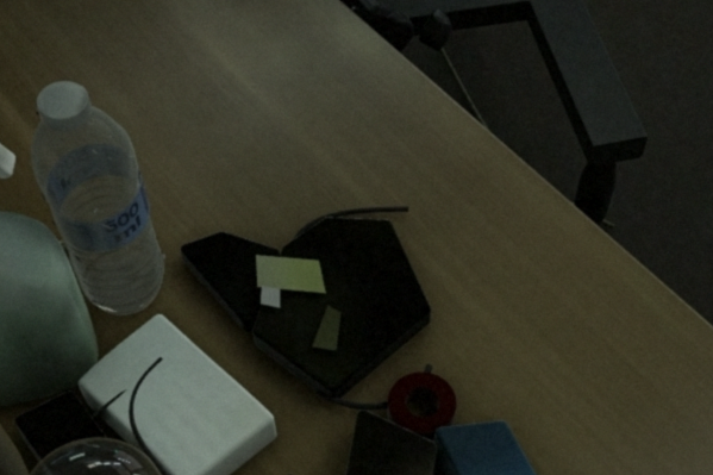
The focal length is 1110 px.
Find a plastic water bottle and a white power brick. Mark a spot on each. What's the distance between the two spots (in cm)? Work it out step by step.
Plastic water bottle: at (81, 170), depth ≈ 67.5 cm
White power brick: at (173, 419), depth ≈ 73.9 cm
Difference in the image plane ≈ 16.1 cm
Depth difference = 73.9 − 67.5 = 6.4 cm
Total distance = √(difference in the image plane² + depth difference²) = √(16.1² + 6.4²) = 17.3 cm
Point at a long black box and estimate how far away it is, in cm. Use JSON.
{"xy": [388, 448], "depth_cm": 73.5}
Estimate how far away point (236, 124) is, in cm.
90.9
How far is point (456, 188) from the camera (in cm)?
88.1
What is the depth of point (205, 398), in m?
0.748
